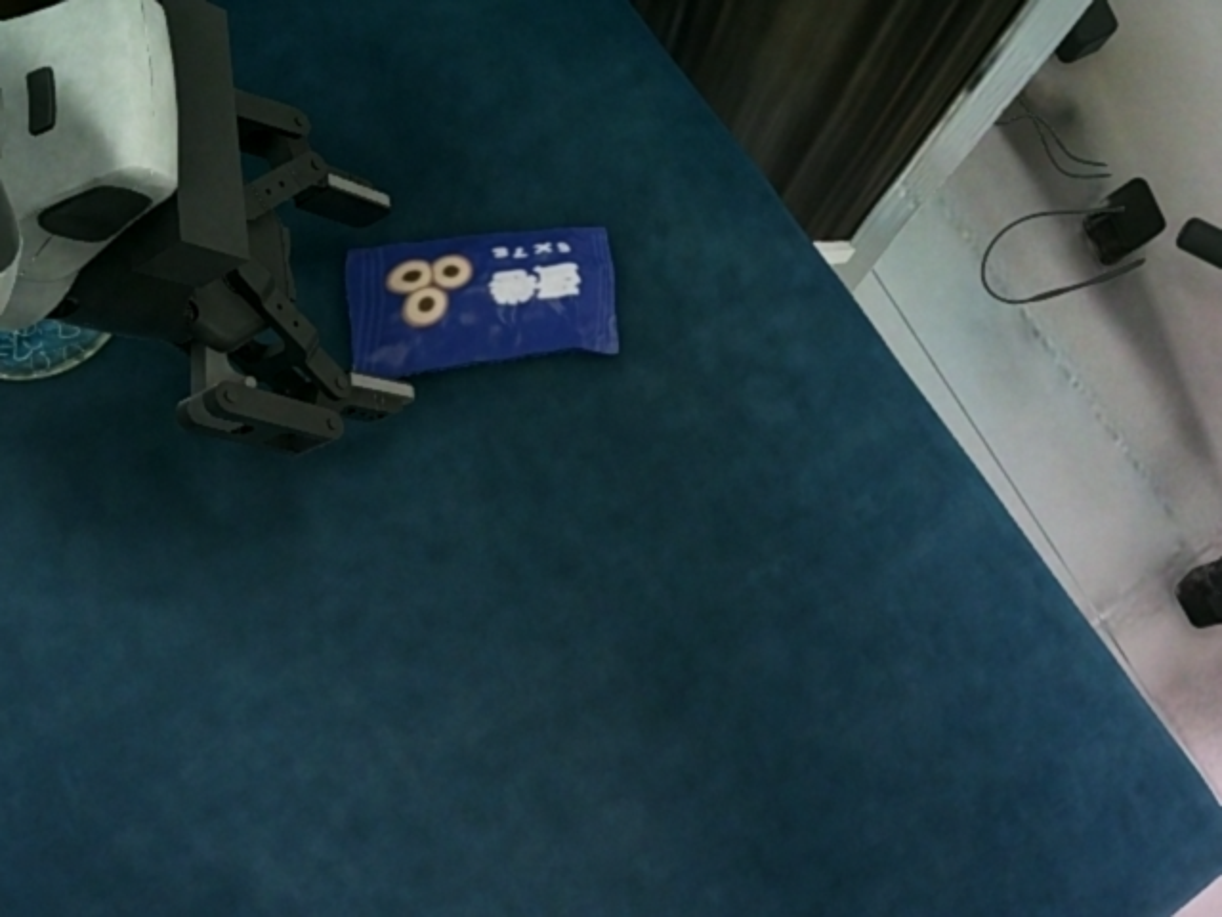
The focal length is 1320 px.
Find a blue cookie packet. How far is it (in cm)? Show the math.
Location: (527, 298)
Edge pixels: (349, 315), (614, 287)
Size in pixels = √((614 − 349)² + (315 − 287)²) = 266 px
True size ≈ 12.3 cm
Depth = focal length × true size ÷ size in pixels = 1320 × 12.3 ÷ 266 = 61.0 cm
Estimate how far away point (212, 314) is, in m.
0.481
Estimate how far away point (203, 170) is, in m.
0.407
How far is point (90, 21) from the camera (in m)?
0.390
